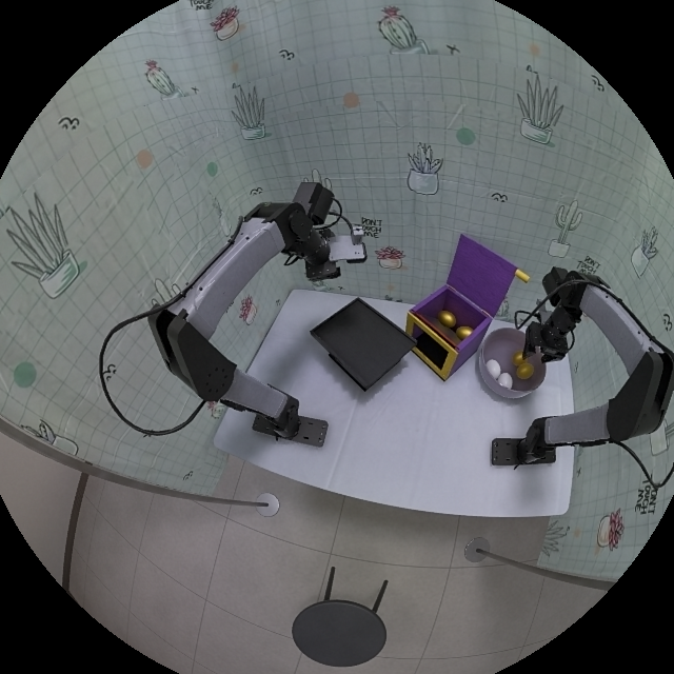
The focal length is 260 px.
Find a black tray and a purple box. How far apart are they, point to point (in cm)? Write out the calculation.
Black tray: pixel (364, 344), depth: about 64.1 cm
Purple box: pixel (486, 279), depth: about 54.7 cm
Difference across the image: about 33.8 cm
Depth difference = 64.1 - 54.7 = 9.4 cm
Total distance = sqrt(difference across the image^2 + depth difference^2) = sqrt(33.8^2 + 9.4^2) = 35.1 cm
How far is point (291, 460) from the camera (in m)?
0.586
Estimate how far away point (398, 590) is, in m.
0.772
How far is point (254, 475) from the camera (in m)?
1.236
